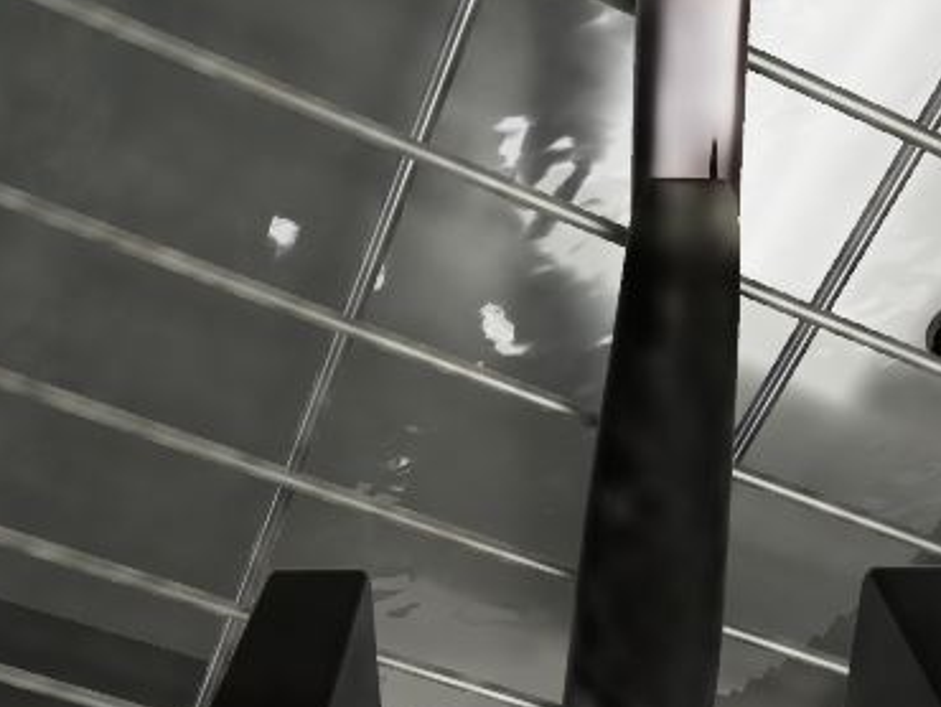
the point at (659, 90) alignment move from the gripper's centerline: 8 mm right, then 38 mm up
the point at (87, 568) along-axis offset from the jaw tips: 71 mm
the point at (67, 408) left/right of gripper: left
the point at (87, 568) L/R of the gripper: left
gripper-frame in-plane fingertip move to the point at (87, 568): 76 mm left, then 35 mm down
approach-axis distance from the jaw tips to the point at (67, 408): 70 mm
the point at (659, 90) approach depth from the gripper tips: 59 mm
